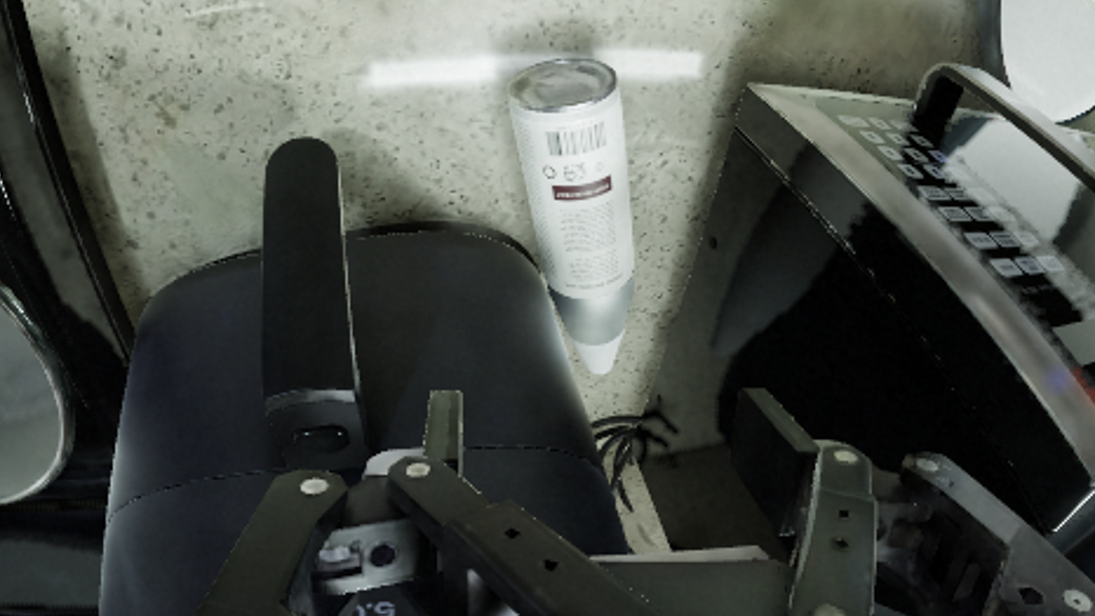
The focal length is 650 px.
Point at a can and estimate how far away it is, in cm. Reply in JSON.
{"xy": [555, 106], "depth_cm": 27.3}
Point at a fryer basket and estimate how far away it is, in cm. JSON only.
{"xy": [454, 311], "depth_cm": 31.0}
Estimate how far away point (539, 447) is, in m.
0.266
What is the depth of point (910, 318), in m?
0.213
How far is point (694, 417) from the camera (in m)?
0.406
